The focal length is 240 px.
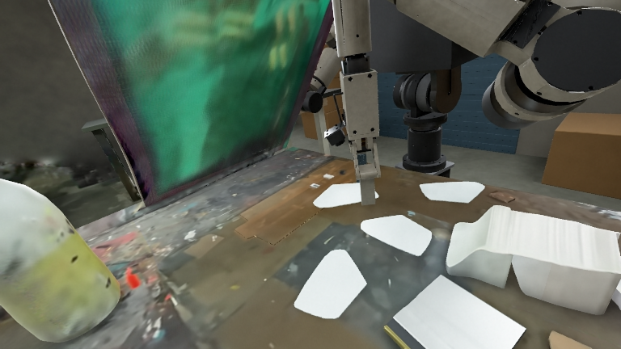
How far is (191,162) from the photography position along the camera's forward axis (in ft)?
1.84

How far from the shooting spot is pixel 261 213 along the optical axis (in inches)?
18.74

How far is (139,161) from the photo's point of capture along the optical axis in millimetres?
461

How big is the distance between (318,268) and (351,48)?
0.928 feet

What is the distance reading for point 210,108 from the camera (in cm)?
47.7

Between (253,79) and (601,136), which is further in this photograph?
(601,136)

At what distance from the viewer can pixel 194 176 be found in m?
0.61

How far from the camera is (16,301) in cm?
25.5

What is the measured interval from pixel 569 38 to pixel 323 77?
0.79m

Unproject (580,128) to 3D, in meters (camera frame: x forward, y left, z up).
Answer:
(1.524, -1.689, 0.286)

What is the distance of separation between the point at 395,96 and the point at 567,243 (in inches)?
24.44

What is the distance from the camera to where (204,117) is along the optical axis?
48.3 centimetres

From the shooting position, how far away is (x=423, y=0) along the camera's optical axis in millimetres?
252

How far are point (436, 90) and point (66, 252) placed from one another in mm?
778

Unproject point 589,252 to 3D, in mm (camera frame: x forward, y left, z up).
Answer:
(219, -252, -70)

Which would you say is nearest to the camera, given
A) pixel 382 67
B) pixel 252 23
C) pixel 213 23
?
pixel 213 23

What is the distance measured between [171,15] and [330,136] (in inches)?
10.24

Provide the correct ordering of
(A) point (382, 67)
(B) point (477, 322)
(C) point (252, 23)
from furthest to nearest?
(A) point (382, 67)
(C) point (252, 23)
(B) point (477, 322)

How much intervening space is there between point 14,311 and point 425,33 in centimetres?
80.8

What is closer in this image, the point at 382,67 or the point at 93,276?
the point at 93,276

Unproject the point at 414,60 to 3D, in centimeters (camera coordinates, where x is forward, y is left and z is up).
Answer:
(61.7, -26.4, 29.0)

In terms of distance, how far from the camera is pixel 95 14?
0.882 feet

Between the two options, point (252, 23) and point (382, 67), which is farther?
point (382, 67)
